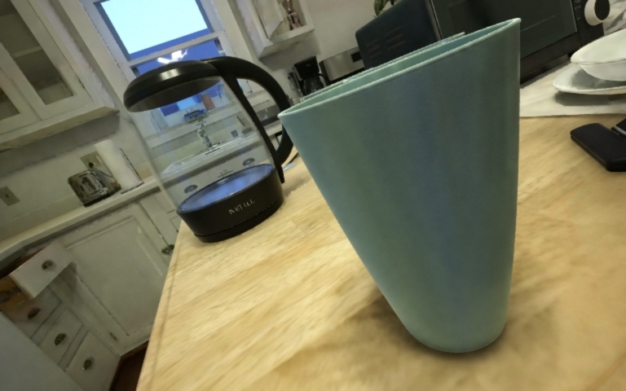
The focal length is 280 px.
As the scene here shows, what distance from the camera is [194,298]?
0.265 m

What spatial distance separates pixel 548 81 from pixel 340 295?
1.665 ft

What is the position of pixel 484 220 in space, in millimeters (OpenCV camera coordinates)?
(57, 8, 91)

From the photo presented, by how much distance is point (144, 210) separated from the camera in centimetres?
150.4

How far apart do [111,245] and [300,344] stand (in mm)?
1718

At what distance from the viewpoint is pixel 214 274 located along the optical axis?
0.295 metres

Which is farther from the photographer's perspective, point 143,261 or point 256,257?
point 143,261

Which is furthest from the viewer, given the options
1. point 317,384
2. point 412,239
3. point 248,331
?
point 248,331

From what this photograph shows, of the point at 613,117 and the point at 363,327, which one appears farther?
the point at 613,117

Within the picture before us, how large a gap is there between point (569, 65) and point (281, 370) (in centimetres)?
67.3

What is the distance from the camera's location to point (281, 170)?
421mm

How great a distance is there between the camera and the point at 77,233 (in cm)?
141.9

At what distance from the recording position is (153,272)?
1.595 m

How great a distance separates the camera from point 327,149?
0.088 m

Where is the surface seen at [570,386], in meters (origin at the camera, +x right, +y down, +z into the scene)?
(0.097, 0.072, 0.104)

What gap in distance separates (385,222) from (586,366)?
0.101 meters

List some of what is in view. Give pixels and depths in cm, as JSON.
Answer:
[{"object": "kitchen drawer", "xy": [31, 278], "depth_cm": 110.2}, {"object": "glass electric kettle", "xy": [207, 135], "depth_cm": 32.0}]

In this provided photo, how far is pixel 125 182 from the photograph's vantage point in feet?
4.999
